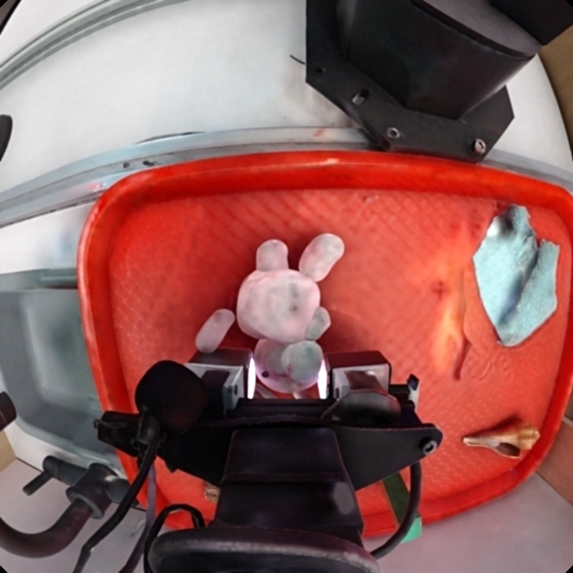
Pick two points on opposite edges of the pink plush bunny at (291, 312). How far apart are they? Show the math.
True span ≈ 4.2 cm
Opposite edges: (237, 302), (329, 319)
Span in the image = √((329 − 237)² + (319 − 302)²) = 94 px
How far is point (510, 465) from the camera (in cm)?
17.5
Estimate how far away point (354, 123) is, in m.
0.171
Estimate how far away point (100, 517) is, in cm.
14.1
